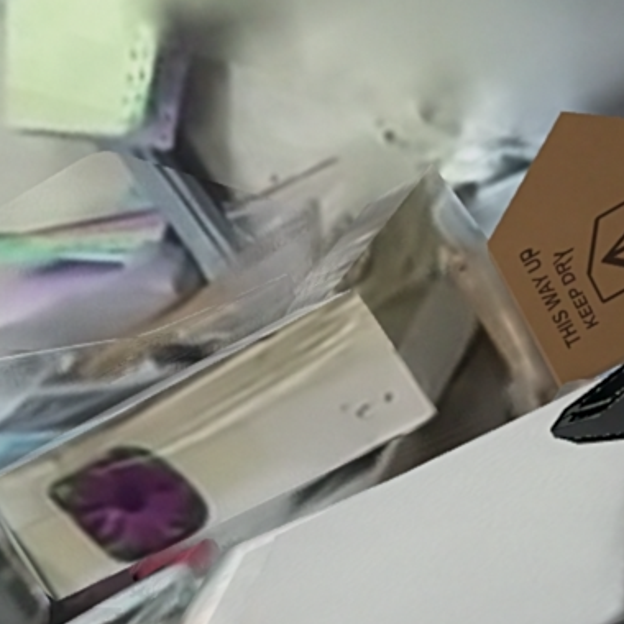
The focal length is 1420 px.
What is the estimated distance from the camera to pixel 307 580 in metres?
0.574

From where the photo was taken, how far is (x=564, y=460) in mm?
539

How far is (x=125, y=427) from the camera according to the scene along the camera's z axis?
778 millimetres

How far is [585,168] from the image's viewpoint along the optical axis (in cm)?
66.7

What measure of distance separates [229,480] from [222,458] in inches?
0.51

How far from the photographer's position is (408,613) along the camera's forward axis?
49.7 cm

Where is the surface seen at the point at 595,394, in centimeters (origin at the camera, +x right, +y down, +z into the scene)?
(9.2, 2.7, 45.8)

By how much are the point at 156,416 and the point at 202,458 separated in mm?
34

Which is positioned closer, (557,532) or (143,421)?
(557,532)

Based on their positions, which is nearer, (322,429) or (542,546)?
(542,546)

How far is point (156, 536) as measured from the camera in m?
0.795

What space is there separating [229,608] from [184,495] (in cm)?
19.0

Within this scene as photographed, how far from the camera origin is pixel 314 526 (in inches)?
24.62

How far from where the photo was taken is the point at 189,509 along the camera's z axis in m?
0.789

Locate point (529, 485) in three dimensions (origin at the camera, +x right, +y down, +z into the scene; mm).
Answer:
(83, 66, 537)

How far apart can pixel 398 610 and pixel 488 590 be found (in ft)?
0.133
